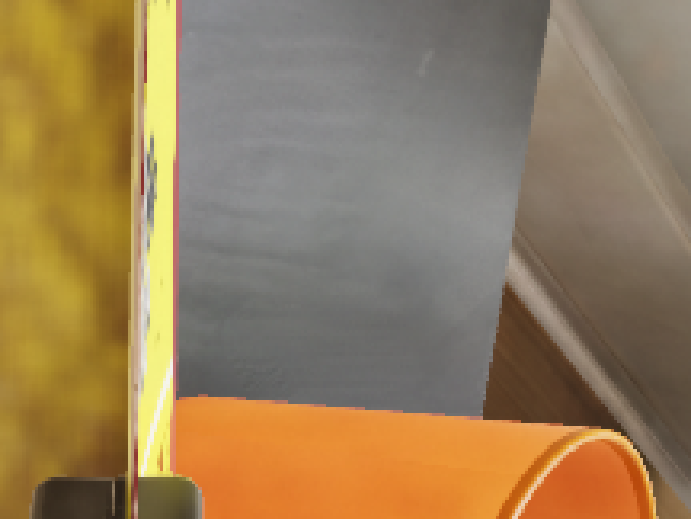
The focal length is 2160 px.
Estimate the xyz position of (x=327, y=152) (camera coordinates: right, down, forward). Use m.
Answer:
(-0.004, -0.021, 0.431)

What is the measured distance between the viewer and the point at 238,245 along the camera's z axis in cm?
40.8

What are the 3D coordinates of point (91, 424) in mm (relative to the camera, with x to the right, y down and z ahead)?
(-29, 19, 250)

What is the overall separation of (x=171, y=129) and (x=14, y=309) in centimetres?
2.8

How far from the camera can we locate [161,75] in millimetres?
219

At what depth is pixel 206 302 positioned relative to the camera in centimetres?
40.2

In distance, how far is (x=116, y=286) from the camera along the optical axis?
0.25m

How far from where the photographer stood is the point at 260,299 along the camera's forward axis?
41.8 cm

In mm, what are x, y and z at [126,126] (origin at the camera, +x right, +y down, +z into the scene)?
(-25, -15, 243)

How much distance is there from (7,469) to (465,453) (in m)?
0.11

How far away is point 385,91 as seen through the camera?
447 mm

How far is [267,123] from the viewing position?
0.41m

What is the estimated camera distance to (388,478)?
34.3cm

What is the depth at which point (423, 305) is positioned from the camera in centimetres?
47.7

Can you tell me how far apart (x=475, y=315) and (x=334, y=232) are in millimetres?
72
